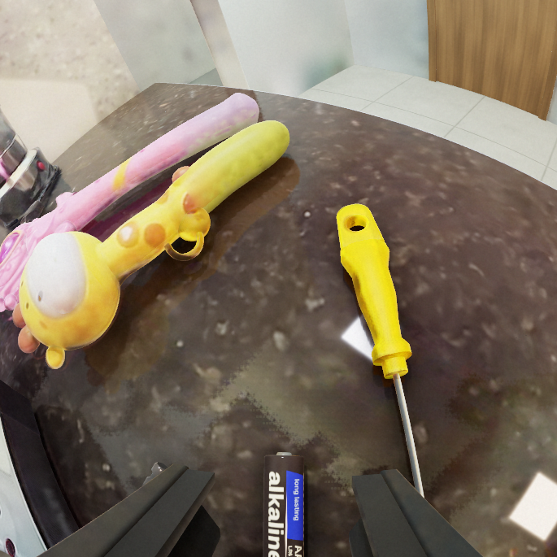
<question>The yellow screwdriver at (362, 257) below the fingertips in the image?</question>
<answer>No.</answer>
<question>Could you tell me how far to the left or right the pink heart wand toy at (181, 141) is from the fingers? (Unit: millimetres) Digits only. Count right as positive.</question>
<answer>-85</answer>
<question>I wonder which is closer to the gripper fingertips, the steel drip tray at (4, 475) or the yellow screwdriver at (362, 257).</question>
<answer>yellow screwdriver</answer>
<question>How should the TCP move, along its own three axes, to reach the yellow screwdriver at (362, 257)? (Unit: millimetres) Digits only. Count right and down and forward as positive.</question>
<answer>29, -79, 52</answer>
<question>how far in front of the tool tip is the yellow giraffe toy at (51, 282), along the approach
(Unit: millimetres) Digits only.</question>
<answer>38</answer>
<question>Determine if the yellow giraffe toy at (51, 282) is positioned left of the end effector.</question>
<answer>Yes.</answer>
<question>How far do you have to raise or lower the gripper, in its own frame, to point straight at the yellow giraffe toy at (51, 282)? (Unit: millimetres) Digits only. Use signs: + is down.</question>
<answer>-67</answer>
